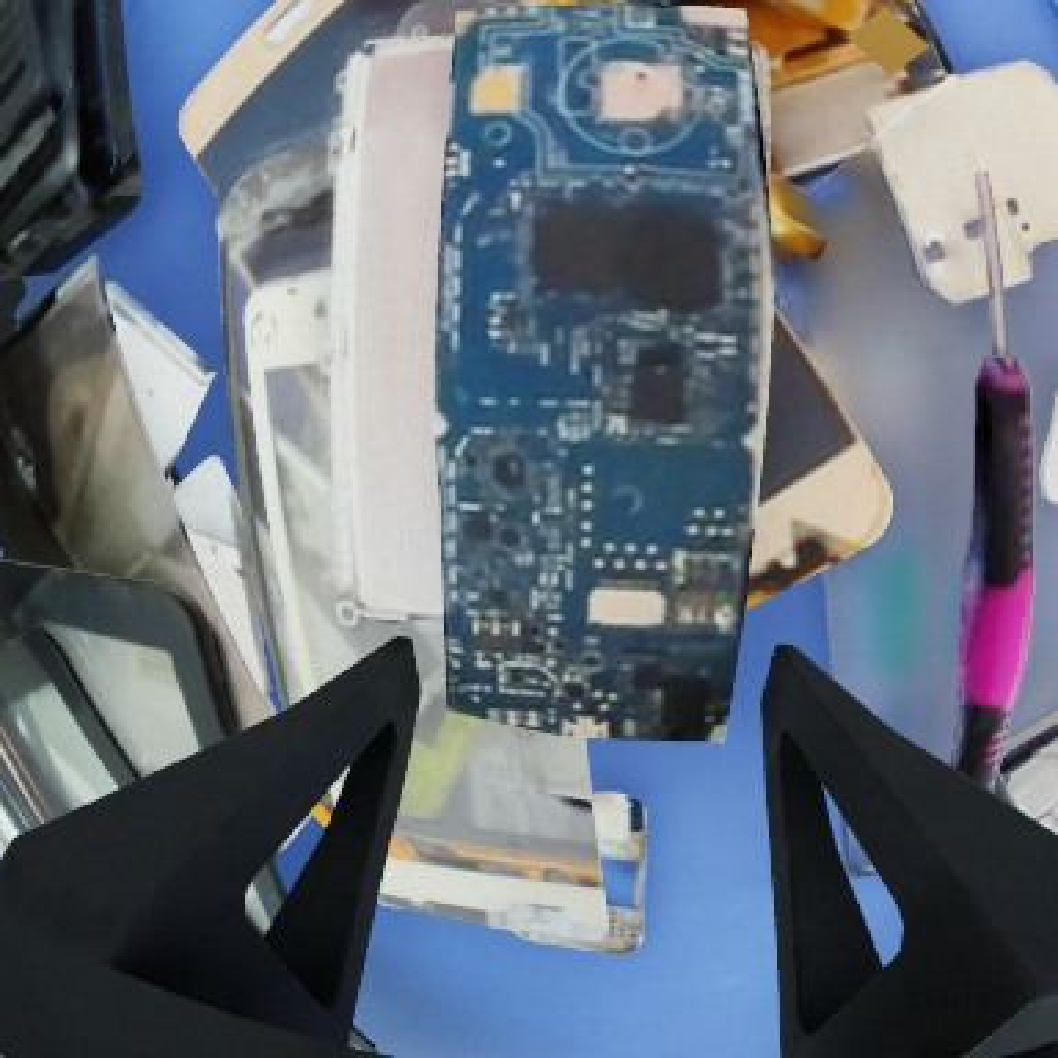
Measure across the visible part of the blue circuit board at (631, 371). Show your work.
Physical size ≈ 5.0 cm
Opposite edges: (435, 366), (768, 375)
Size in pixels = √((768 − 435)² + (375 − 366)²) = 333 px
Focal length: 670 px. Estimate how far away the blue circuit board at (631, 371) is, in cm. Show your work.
Distance from the camera = focal length × physical size / size in pixels = 670 × 5.0 / 333 = 10.1 cm
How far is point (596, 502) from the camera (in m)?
0.101
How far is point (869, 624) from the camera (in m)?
0.134
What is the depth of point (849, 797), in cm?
7.0
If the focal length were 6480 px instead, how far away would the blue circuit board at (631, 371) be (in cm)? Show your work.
Distance from the camera = focal length × physical size / size in pixels = 6480 × 5.0 / 333 = 97.3 cm
